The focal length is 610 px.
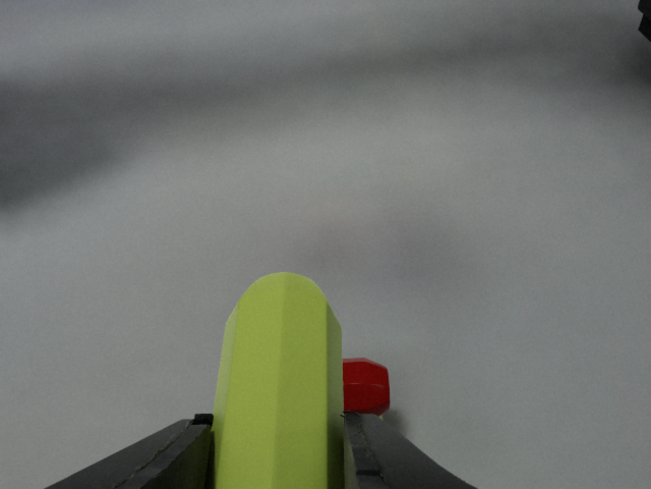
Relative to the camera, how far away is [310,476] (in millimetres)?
78

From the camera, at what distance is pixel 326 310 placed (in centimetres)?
9.9

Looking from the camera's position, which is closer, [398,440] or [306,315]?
[398,440]

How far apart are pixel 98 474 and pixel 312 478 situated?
28mm

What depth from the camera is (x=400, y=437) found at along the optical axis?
2.97 inches

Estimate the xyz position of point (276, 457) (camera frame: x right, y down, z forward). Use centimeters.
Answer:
(-0.6, 2.7, 7.8)

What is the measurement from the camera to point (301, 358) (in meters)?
0.090

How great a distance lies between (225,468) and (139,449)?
0.012 m

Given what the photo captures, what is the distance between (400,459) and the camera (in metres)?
0.064

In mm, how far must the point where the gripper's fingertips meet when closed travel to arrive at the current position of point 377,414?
98

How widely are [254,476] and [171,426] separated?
0.016 m

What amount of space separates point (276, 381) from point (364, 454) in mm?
23

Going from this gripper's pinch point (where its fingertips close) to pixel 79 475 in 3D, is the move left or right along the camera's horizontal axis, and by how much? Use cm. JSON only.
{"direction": "left", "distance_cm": 1.8}

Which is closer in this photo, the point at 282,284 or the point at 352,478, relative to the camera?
the point at 352,478

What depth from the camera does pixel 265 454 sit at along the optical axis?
7.8 cm

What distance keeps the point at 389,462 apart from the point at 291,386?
26mm

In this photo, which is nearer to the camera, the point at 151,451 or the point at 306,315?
the point at 151,451

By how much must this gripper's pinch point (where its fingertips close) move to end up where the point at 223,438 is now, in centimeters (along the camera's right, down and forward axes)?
(-0.7, -0.5, -1.0)

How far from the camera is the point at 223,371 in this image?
95 mm

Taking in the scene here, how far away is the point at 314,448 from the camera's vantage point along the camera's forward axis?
0.267 feet

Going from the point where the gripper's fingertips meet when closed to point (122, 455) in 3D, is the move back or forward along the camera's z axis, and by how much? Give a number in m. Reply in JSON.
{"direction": "back", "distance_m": 0.023}

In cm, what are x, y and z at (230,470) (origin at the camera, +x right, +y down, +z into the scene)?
(-1.2, 2.9, 7.9)

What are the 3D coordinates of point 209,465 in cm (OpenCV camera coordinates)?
(-1.6, 3.1, 8.5)

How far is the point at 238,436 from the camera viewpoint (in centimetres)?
8.2
